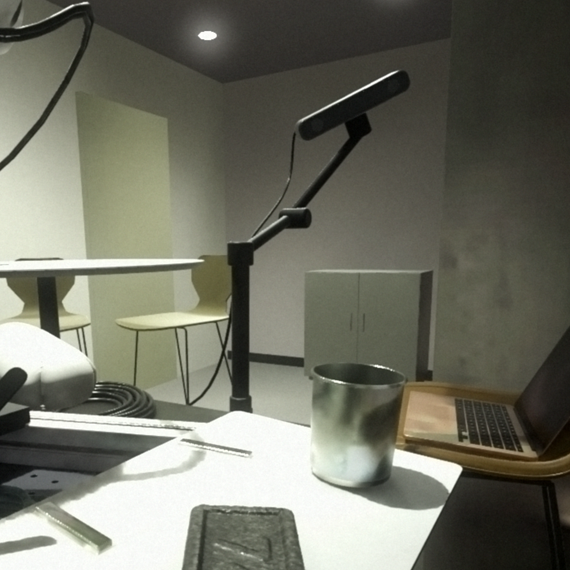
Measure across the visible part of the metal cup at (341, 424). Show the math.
Real size ≈ 5.6 cm
Endpoints: (310, 424), (398, 425)
Apparent size = √((398 - 310)² + (425 - 424)²) = 88 px
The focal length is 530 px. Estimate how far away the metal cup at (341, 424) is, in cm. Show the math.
Depth = focal length × real size / apparent size = 530 × 5.6 / 88 = 33.7 cm
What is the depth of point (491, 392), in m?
1.19
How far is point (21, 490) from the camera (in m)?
0.37
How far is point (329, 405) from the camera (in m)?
0.34
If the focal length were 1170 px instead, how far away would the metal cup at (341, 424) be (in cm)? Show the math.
Depth = focal length × real size / apparent size = 1170 × 5.6 / 88 = 74.5 cm
